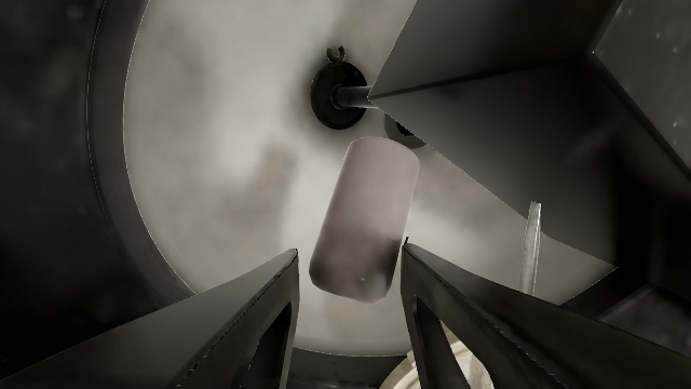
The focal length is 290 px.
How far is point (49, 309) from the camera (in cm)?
11.0
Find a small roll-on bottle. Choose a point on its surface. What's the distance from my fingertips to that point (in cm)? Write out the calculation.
Where the fingertips would meet: pixel (350, 262), depth ≈ 9.9 cm
Small roll-on bottle: pixel (367, 197), depth ≈ 9.5 cm
Forward = object depth - fingertip depth = 9.5 - 9.9 = -0.4 cm
Right of the fingertips ≈ 0.6 cm
Down from the fingertips ≈ -2.2 cm
Straight-line distance = sqrt(forward^2 + right^2 + down^2) = sqrt((-0.4)^2 + 0.6^2 + (-2.2)^2) = 2.3 cm
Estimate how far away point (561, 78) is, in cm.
6.0
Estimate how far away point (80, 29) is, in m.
0.098
